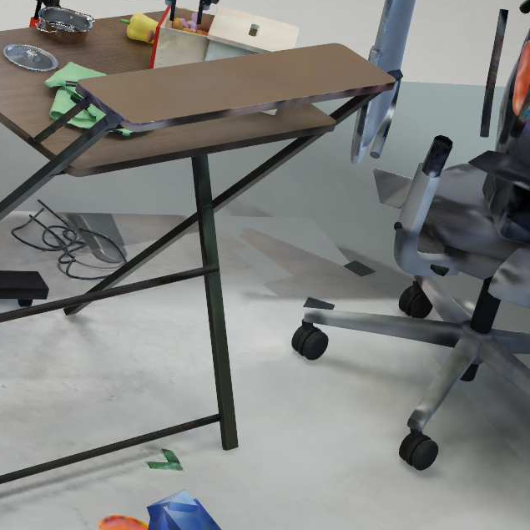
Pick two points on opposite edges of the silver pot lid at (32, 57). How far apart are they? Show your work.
Physical span: about 9.9 cm
Edge pixels: (3, 48), (57, 66)
Span in the image = sqrt((57 - 3)^2 + (66 - 48)^2) = 57 px
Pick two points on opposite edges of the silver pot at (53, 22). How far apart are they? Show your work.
Physical span: about 8.9 cm
Edge pixels: (40, 19), (88, 32)
Span in the image = sqrt((88 - 40)^2 + (32 - 19)^2) = 50 px
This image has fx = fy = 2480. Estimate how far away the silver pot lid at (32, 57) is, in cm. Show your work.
Depth = focal length * physical span / span in the image = 2480 * 9.9 / 57 = 430.7 cm
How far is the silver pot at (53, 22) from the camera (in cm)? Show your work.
Depth = focal length * physical span / span in the image = 2480 * 8.9 / 50 = 441.4 cm
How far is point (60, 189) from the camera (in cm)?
549.2
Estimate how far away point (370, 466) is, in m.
4.734
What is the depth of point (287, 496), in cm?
456.6
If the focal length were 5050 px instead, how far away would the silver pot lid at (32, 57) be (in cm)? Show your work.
Depth = focal length * physical span / span in the image = 5050 * 9.9 / 57 = 877.1 cm
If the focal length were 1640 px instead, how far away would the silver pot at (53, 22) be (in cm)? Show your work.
Depth = focal length * physical span / span in the image = 1640 * 8.9 / 50 = 291.9 cm
